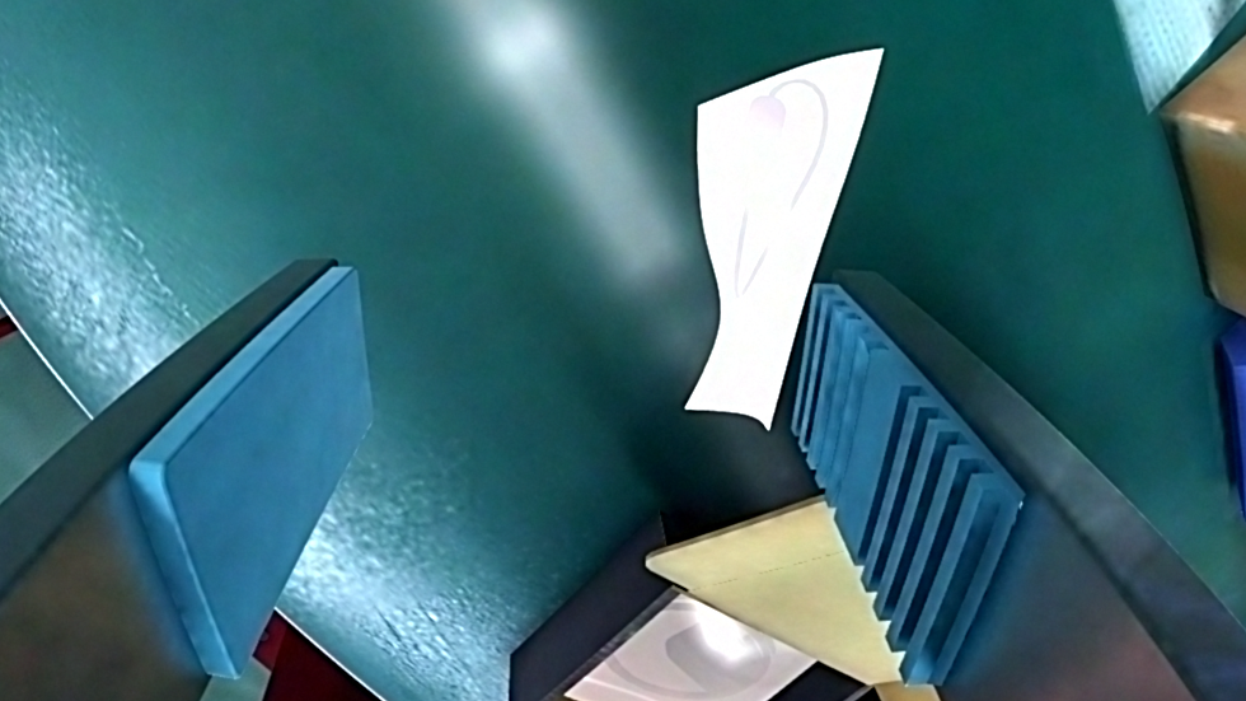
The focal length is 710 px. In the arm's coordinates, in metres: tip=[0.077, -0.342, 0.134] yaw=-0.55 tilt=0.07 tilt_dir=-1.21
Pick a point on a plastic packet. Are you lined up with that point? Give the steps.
Plastic packet: pixel (769, 199)
Going straight down, the gripper lands at: (567, 178)
Gap right in the image ≈ 0.050 m
Gap up in the image ≈ -0.001 m
Image right, in the arm's axes = (cos(yaw), sin(yaw)) = (cos(-0.55), sin(-0.55)) = (0.853, -0.523)
Image up, in the arm's axes = (-sin(yaw), cos(yaw)) = (0.523, 0.853)
Move = gap right * image right + gap up * image up = 0.050 * (0.853, -0.523) + (-0.001) * (0.523, 0.853) = (0.042, -0.027) m
New position = tip + move = (0.077, -0.342) + (0.042, -0.027) = (0.119, -0.369) m
Distance to move = sqrt(0.042^2 + (-0.027)^2) = 0.050 m
Lined up (within 0.02 m)? 0.050 >= 0.02, so no
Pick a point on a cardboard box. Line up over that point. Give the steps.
Cardboard box: pixel (741, 566)
Going straight down, the gripper lands at: (567, 178)
Gap right in the image ≈ 0.043 m
Gap up in the image ≈ -0.084 m
Image right, in the arm's axes = (cos(yaw), sin(yaw)) = (cos(-0.55), sin(-0.55)) = (0.853, -0.523)
Image up, in the arm's axes = (-sin(yaw), cos(yaw)) = (0.523, 0.853)
Move = gap right * image right + gap up * image up = 0.043 * (0.853, -0.523) + (-0.084) * (0.523, 0.853) = (-0.007, -0.094) m
New position = tip + move = (0.077, -0.342) + (-0.007, -0.094) = (0.070, -0.436) m
Distance to move = sqrt((-0.007)^2 + (-0.094)^2) = 0.094 m
Lined up before the move (within 0.02 m)? 0.094 >= 0.02, so no
